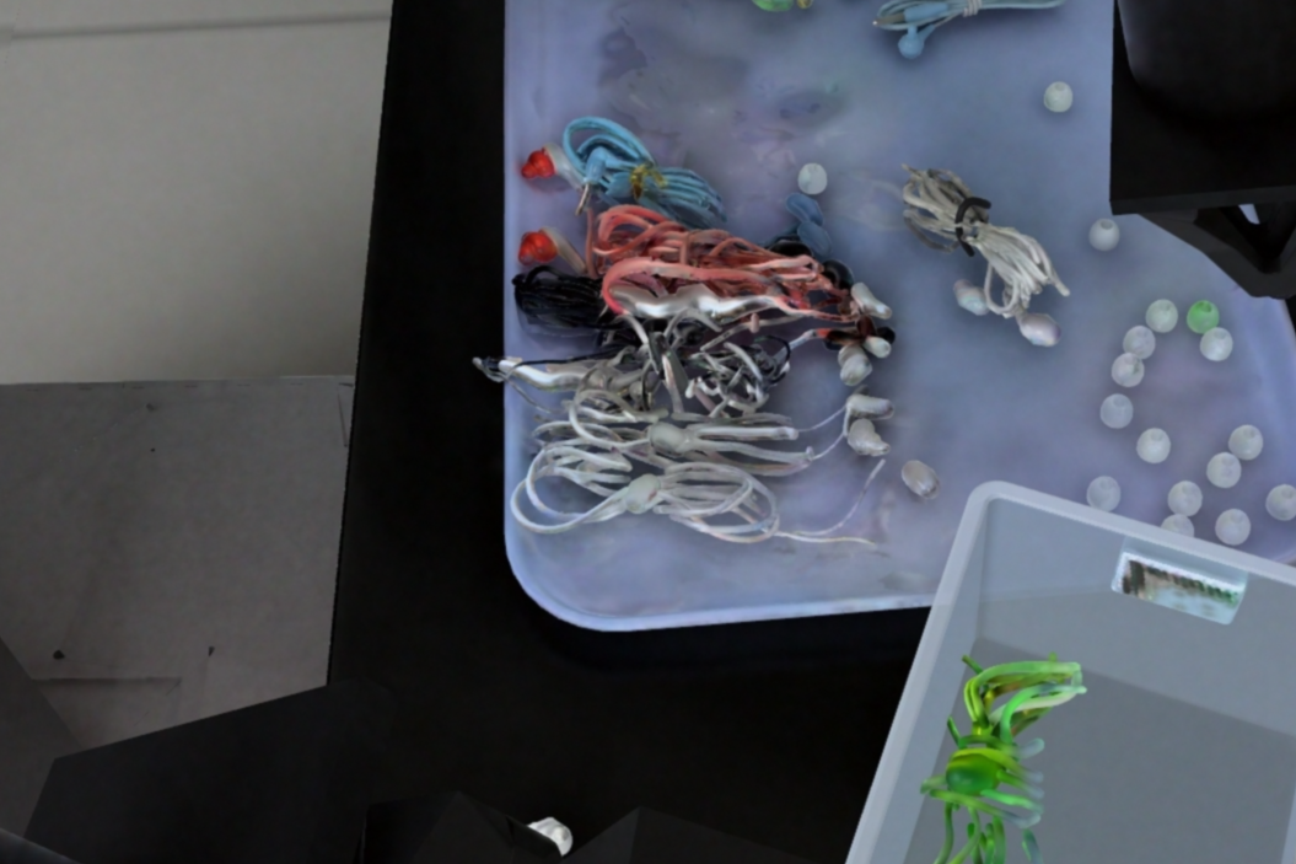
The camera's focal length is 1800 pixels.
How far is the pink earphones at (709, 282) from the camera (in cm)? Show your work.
Actual size ≈ 11.8 cm
Edges: (528, 232), (849, 321)
Size in the image = sqrt((849 - 528)^2 + (321 - 232)^2) = 333 px
Distance = focal length * actual size / size in the image = 1800 * 11.8 / 333 = 63.8 cm
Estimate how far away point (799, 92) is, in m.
0.689
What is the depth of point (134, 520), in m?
0.817
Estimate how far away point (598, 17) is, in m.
0.715
